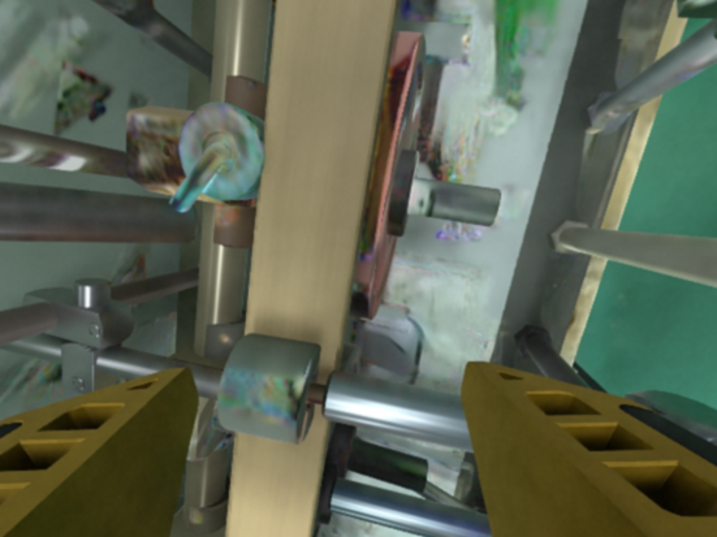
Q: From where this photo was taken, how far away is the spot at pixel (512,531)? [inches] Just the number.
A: 2.7
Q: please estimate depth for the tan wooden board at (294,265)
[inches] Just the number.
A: 7.0
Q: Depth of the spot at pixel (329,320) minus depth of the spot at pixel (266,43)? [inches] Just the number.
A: -6.7
